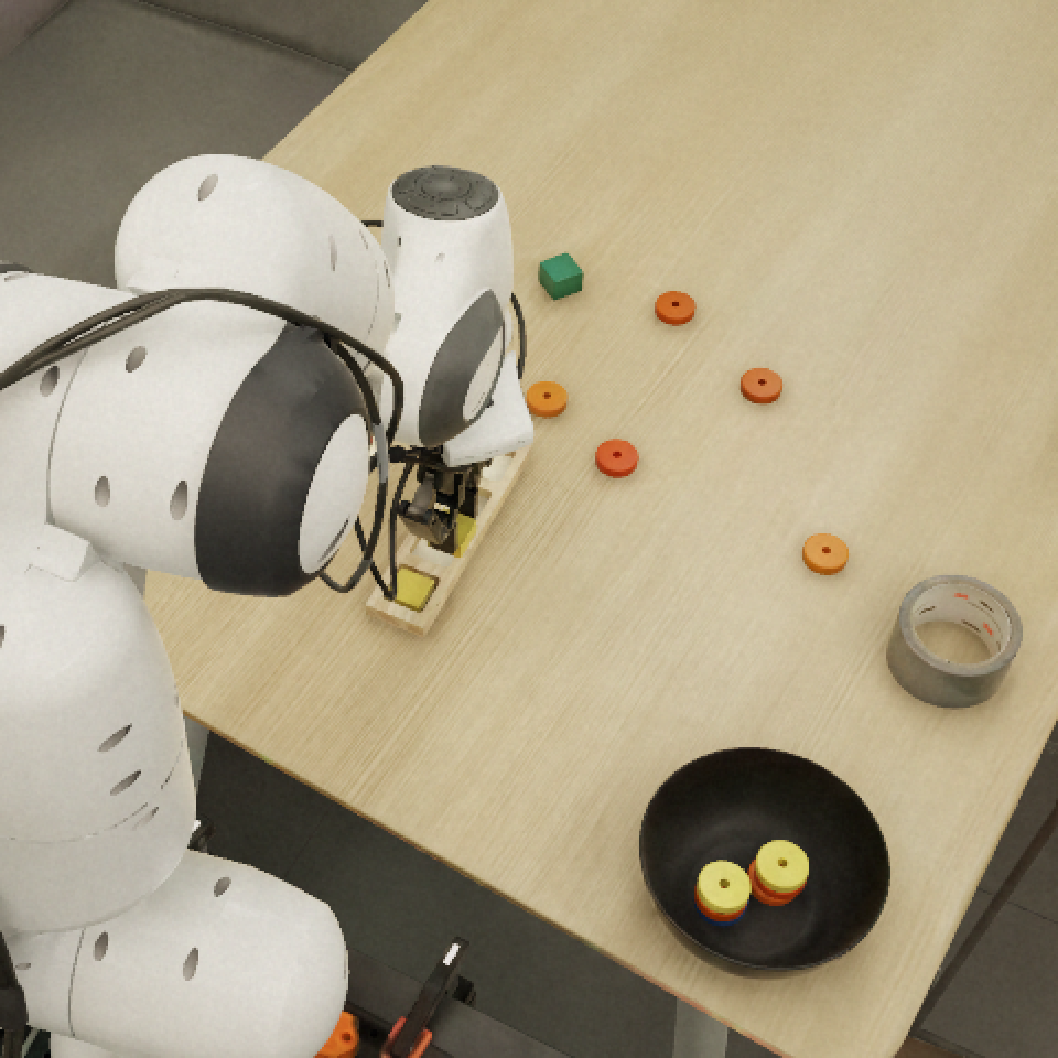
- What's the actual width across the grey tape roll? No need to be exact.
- 0.1m
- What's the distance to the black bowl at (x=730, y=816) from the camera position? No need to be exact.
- 1.3m
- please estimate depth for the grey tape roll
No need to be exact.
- 1.3m
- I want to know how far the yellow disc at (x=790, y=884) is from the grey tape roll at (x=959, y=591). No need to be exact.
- 0.3m
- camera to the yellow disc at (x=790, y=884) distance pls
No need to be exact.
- 1.2m
